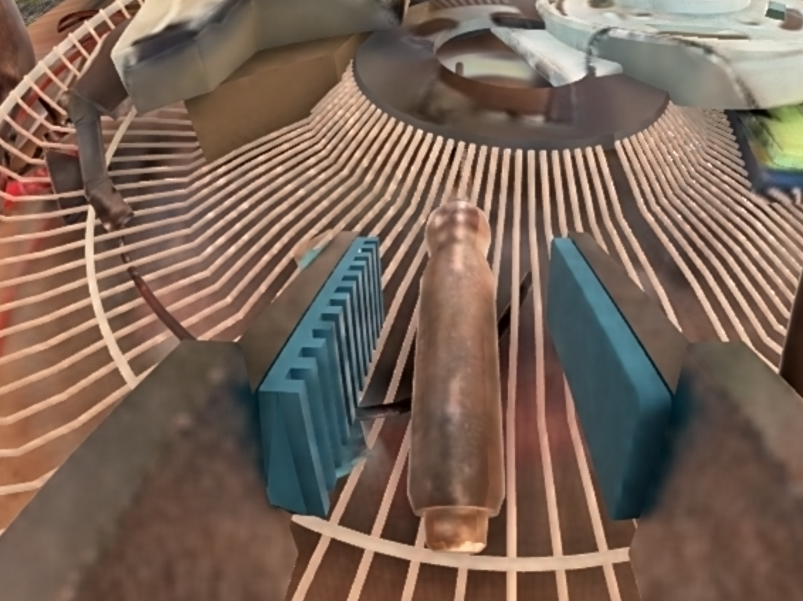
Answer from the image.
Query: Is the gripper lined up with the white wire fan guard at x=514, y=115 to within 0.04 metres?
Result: yes
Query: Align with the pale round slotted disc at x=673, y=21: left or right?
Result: right
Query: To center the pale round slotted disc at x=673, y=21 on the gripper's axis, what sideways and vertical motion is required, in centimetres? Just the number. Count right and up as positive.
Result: [6.3, 5.7]
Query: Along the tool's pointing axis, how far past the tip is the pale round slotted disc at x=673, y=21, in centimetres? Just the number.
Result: 6.6
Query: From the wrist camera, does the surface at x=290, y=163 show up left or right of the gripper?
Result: left
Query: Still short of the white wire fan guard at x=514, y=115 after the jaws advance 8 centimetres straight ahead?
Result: no
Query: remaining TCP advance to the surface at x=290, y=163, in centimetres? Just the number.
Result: 4.2
